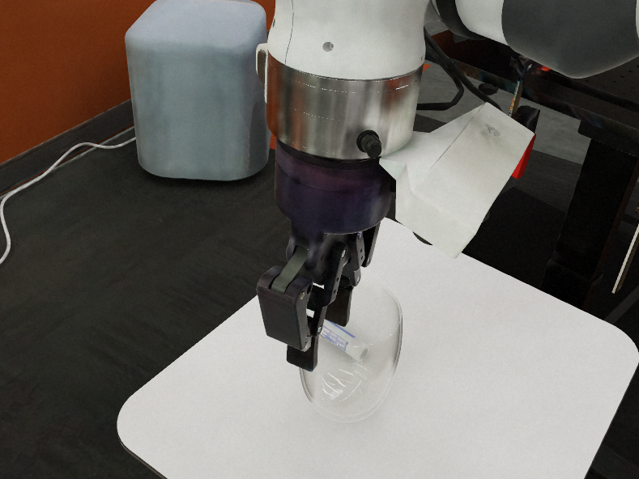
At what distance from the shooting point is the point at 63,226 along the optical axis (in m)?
1.802

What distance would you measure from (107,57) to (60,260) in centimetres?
73.5

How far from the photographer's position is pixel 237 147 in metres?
1.888

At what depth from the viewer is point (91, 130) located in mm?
2108

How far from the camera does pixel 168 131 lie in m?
1.854

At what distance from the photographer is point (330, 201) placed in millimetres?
375

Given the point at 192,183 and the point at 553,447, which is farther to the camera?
the point at 192,183

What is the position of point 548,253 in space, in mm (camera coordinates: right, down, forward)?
(573, 35, 1627)

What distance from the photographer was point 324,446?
0.560 metres

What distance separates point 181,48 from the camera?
1.712 metres

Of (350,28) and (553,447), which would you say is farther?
(553,447)

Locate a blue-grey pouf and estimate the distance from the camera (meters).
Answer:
(212, 84), 1.763 meters

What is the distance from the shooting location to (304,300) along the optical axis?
39.3 cm

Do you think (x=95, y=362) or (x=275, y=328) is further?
(x=95, y=362)

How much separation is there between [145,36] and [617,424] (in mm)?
1481

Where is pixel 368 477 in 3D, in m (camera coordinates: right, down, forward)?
(0.040, 0.196, 0.538)

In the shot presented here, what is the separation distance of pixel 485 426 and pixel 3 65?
1683mm

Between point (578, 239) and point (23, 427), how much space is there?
109.2 cm
